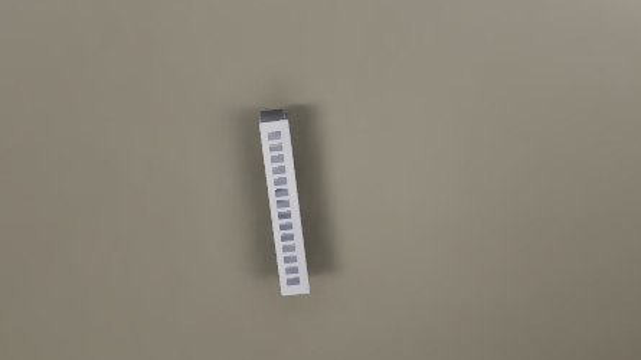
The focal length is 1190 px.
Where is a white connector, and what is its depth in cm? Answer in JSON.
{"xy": [291, 255], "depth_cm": 20.2}
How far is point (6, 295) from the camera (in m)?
0.211
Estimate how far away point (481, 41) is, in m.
0.198
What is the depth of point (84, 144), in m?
0.204
